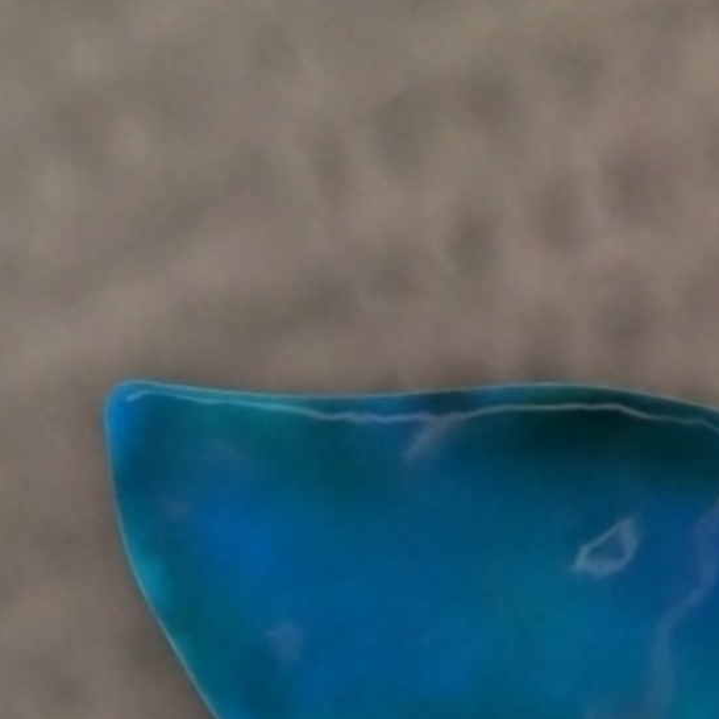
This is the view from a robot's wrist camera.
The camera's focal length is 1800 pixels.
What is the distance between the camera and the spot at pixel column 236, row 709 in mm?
142 mm, roughly.
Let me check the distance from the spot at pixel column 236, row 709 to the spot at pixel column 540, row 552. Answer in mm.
About 28 mm.
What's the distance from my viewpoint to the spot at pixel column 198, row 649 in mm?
143 mm or so.
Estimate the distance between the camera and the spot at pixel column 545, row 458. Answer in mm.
The depth is 137 mm.
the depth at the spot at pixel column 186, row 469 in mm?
Estimated at 142 mm.
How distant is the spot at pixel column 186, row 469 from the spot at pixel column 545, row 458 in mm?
I'd say 28 mm.
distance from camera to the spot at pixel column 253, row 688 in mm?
The spot at pixel column 253, row 688 sits about 141 mm away.
